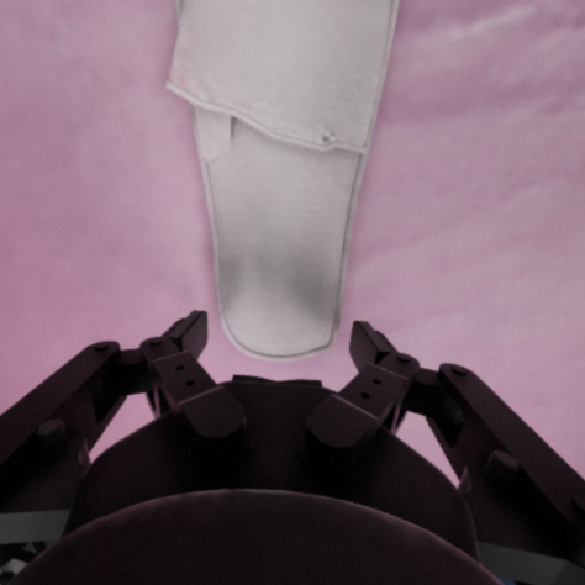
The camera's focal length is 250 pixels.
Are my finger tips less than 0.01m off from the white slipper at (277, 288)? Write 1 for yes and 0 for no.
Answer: 0
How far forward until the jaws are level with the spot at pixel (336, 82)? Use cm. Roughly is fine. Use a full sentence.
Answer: Along the gripper's pointing direction, the spot at pixel (336, 82) lies ahead of the fingertips by 1cm.
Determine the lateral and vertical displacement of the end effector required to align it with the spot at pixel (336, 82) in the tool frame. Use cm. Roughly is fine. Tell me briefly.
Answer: Shift 3cm right and 13cm up.
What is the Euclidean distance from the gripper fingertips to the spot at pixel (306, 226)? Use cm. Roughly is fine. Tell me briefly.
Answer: The spot at pixel (306, 226) sits 6cm from the gripper's fingertips.
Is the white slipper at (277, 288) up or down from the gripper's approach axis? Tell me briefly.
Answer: It's up in the gripper's frame.
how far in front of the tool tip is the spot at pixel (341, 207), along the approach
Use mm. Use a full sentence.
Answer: The along-axis distance from the fingertips to the spot at pixel (341, 207) works out to 16mm.
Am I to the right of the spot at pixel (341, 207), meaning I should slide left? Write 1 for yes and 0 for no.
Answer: 0
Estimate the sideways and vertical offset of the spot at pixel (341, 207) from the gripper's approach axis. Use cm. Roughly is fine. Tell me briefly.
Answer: Move the gripper 4cm right and 7cm up.
